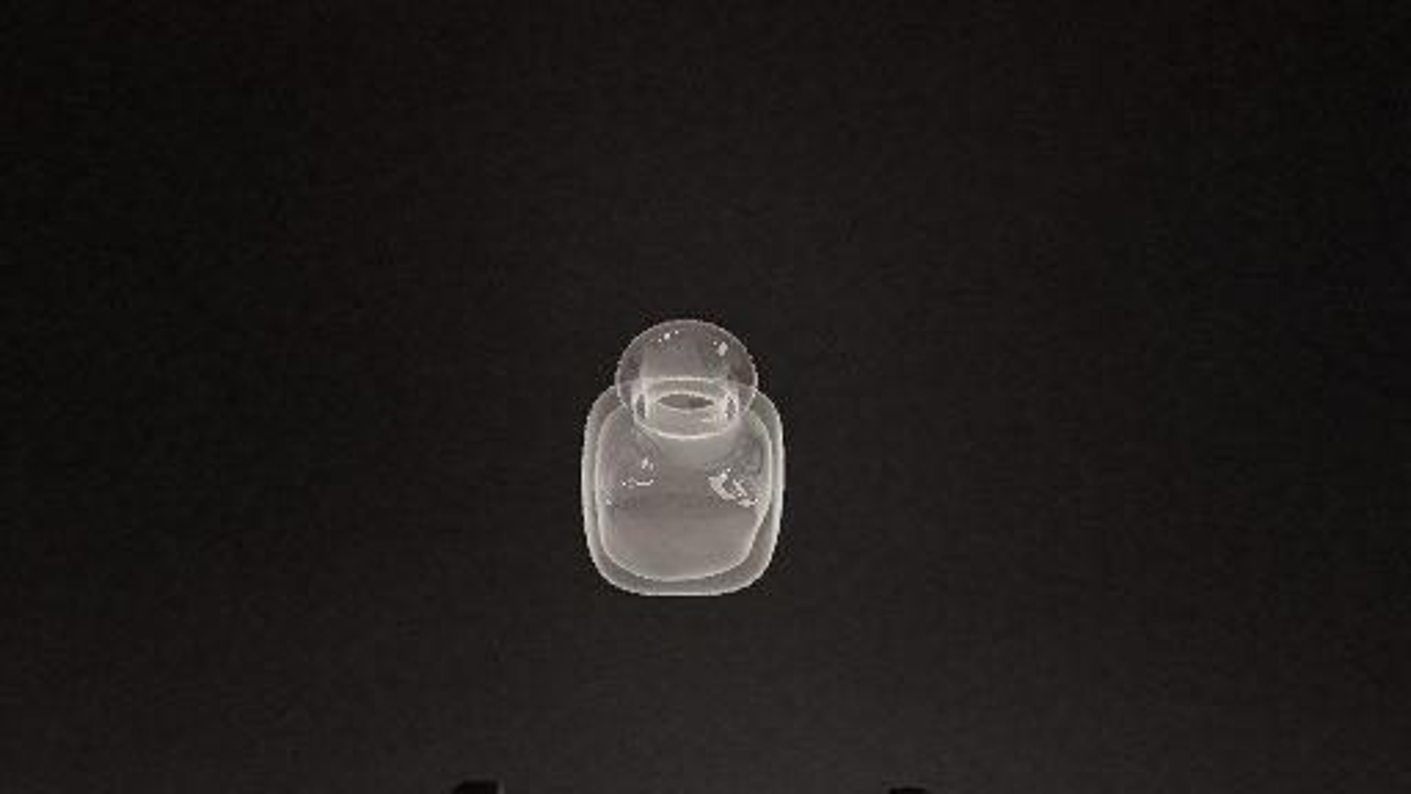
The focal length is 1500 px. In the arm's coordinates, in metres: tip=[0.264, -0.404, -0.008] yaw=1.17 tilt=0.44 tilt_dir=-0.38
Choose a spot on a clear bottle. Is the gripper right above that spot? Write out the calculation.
Clear bottle: pixel (717, 456)
Where the gripper would land: (695, 583)
Gap right in the image ≈ 0.002 m
Gap up in the image ≈ 0.014 m
Image right, in the arm's axes = (cos(yaw), sin(yaw)) = (cos(1.17), sin(1.17)) = (0.390, 0.921)
Image up, in the arm's axes = (-sin(yaw), cos(yaw)) = (-0.921, 0.390)
Move = gap right × image right + gap up × image up = 0.002 × (0.390, 0.921) + 0.014 × (-0.921, 0.390) = (-0.012, 0.007) m
Goal = tip + move = (0.264, -0.404) + (-0.012, 0.007) = (0.252, -0.397) m
Distance to move = √((-0.012)² + 0.007²) = 0.014 m
Lined up (within 0.02 m)? 0.014 < 0.02, so yes
